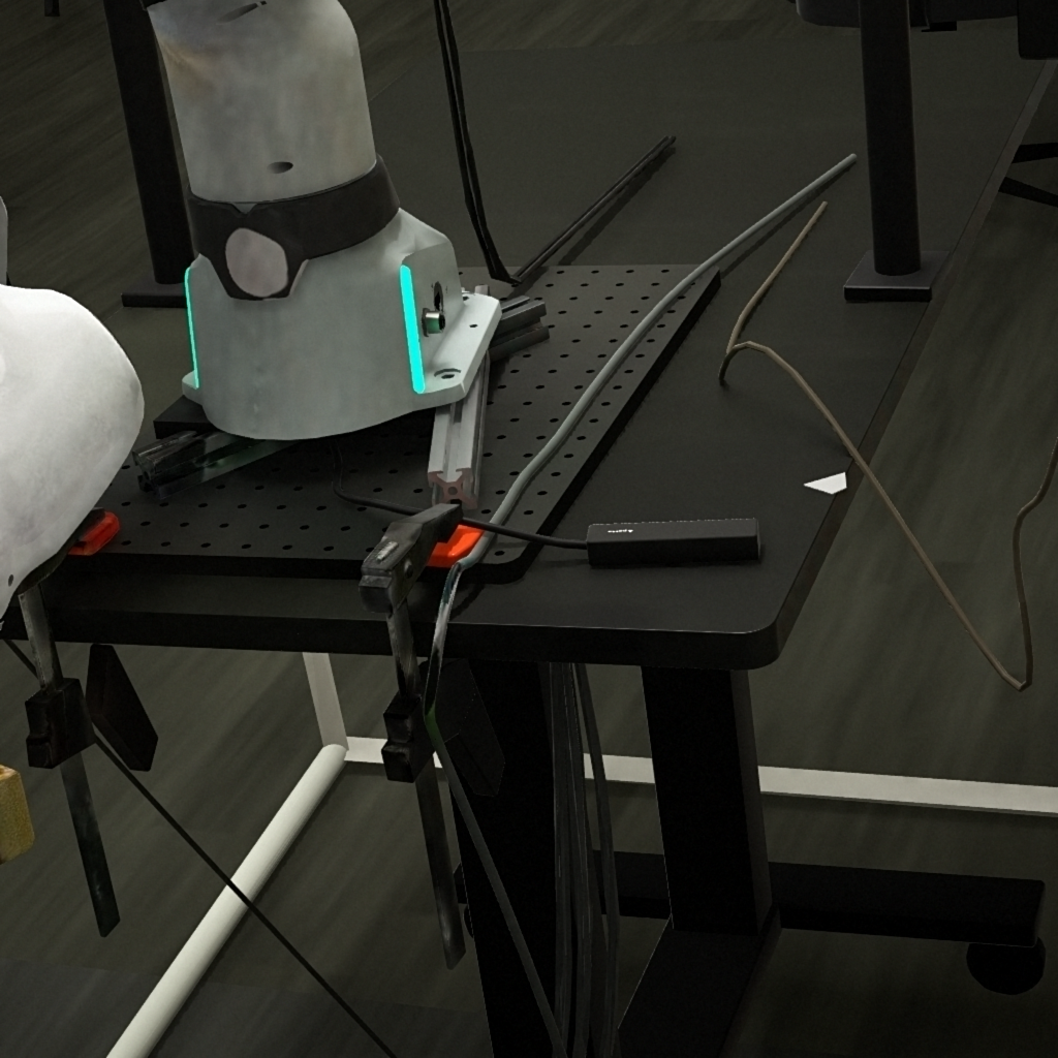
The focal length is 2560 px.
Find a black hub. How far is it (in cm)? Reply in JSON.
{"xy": [600, 549], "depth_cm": 138.8}
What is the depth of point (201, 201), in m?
1.47
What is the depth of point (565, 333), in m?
1.69
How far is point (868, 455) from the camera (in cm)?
151.5
